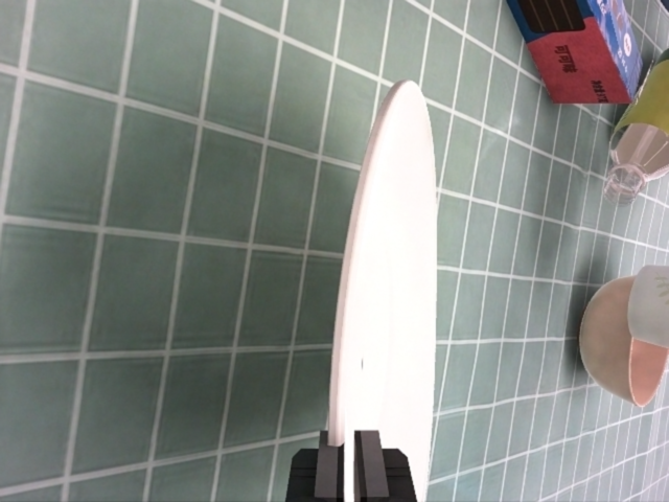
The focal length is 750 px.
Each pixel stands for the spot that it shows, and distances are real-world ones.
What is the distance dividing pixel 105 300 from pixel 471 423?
12.69 inches

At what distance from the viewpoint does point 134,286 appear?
0.292 meters

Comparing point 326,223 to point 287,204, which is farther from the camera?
point 326,223

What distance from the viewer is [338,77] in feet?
1.212

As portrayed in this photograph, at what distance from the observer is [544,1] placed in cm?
47.7

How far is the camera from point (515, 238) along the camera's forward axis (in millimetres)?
547

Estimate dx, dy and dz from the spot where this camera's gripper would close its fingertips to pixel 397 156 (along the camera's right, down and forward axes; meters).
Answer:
(0.021, -0.097, 0.093)

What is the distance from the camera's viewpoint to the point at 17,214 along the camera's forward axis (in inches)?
9.92

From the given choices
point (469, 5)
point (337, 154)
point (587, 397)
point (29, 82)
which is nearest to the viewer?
point (29, 82)

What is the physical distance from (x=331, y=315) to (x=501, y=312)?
19.6cm

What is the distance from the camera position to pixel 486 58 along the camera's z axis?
480mm

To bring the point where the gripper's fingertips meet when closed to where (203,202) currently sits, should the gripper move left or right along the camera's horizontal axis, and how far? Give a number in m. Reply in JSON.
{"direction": "left", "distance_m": 0.059}

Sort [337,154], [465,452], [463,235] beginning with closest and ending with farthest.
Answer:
[337,154] < [463,235] < [465,452]

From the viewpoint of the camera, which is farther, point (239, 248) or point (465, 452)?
point (465, 452)

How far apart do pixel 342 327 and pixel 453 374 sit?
1.047 ft

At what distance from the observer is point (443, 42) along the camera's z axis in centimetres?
43.9

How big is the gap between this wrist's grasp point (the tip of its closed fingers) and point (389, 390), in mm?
139

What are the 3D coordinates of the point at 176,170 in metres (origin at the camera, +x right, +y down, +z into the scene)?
(-0.063, -0.032, 0.300)

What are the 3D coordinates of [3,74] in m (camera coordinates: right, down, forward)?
(-0.106, -0.057, 0.242)

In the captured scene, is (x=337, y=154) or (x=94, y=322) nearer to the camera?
(x=94, y=322)

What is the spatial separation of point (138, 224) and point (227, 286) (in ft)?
0.183

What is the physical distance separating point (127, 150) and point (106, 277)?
0.159 feet

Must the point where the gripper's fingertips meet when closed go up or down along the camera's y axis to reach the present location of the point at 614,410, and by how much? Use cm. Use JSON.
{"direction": "down", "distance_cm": 10.5}

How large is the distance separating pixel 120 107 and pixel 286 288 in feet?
0.403

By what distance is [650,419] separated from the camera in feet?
2.878

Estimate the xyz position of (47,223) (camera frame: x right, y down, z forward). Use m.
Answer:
(-0.100, -0.010, 0.261)

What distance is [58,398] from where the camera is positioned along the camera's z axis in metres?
0.273
